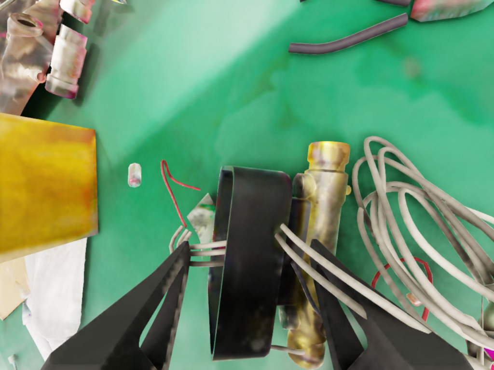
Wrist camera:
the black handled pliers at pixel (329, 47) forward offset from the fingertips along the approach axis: 0.115 m
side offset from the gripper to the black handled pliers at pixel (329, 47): right: 0.067 m
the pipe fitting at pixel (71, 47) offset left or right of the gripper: left: 0.232 m
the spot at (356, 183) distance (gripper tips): 0.091 m
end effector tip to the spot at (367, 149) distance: 0.107 m
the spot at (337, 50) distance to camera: 0.169 m
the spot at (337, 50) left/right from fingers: right: 0.075 m
